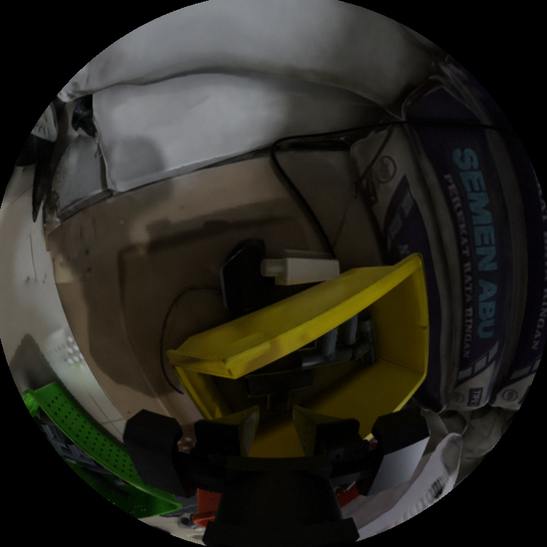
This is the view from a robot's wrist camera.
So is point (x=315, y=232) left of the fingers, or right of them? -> Right, judging by the image.
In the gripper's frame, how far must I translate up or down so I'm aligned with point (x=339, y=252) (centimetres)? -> It's 15.9 centimetres up in the gripper's frame.
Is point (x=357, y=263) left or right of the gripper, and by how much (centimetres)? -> Looks like 10.1 centimetres to the right.
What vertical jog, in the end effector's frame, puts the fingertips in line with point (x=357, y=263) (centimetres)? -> It's 14.9 centimetres up in the gripper's frame.
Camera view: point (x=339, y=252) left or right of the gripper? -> Easy: right.
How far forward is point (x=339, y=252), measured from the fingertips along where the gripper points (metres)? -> 0.036 metres ahead.
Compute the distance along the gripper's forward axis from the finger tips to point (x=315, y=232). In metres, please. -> Approx. 0.022 metres.
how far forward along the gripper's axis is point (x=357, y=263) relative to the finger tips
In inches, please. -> About 1.9 inches.
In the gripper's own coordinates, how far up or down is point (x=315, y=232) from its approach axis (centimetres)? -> The gripper should go 17.7 centimetres up.
